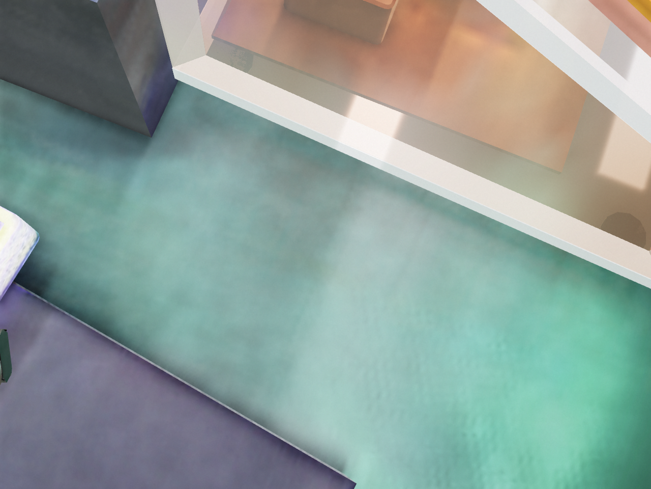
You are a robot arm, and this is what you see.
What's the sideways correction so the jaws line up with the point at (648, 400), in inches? Close to 3.5 in right.
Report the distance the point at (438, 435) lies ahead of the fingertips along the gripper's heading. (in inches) Around 4.4 in to go.
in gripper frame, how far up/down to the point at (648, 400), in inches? Move the gripper 2.7 in down.
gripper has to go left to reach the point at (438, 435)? No.
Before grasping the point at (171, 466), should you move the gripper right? No.
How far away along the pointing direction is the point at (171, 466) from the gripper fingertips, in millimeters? The point at (171, 466) is 79 mm ahead.
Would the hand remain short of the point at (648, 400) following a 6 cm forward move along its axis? Yes.
